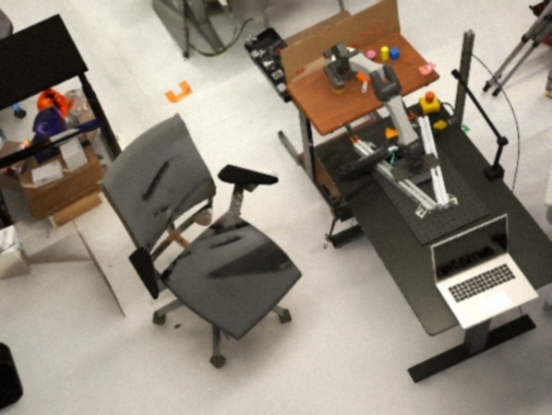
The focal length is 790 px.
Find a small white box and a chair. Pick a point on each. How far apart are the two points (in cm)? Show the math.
Small white box: at (48, 172), depth ≈ 427.0 cm
Chair: at (159, 162), depth ≈ 332.6 cm
Difference across the image ≈ 65.4 cm
Depth difference = 427.0 − 332.6 = 94.4 cm
Total distance = √(difference across the image² + depth difference²) = √(65.4² + 94.4²) = 114.8 cm
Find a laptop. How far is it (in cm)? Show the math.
Position in the image: (479, 267)
Edges: (463, 232), (498, 315)
Apparent size = √((498 − 463)² + (315 − 232)²) = 90 px
True size ≈ 33.5 cm
Distance from the camera = focal length × true size ÷ apparent size = 790 × 33.5 ÷ 90 = 294.1 cm
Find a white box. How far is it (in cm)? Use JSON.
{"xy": [76, 153], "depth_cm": 423.2}
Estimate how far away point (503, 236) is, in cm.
295.9
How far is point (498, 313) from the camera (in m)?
2.907
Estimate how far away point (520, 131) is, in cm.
416.8
